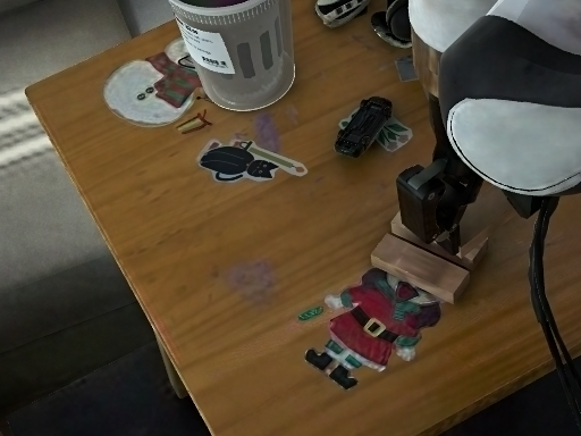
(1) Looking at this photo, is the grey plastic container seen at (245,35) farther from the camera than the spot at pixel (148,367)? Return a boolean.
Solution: False
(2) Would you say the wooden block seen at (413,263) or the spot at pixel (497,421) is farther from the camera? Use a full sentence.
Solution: Between the wooden block seen at (413,263) and the spot at pixel (497,421), the more distant from the lens is the spot at pixel (497,421).
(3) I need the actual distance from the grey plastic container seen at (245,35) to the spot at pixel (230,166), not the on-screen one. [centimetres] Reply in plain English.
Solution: Straight-line distance, the grey plastic container seen at (245,35) to the spot at pixel (230,166): 11.8 centimeters.
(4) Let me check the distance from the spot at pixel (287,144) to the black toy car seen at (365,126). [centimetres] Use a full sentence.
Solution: The vector from the spot at pixel (287,144) to the black toy car seen at (365,126) has a length of 7.3 centimeters.
